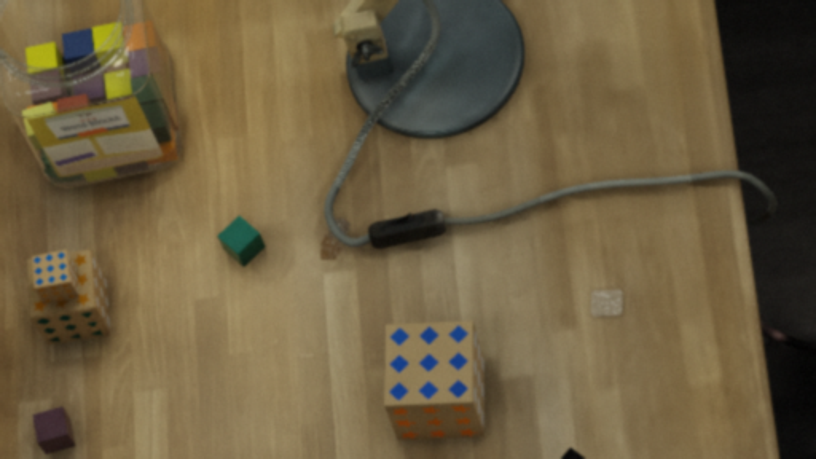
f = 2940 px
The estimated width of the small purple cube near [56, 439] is 0.03 meters.
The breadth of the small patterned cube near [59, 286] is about 0.03 meters.
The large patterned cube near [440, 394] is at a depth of 2.25 meters.
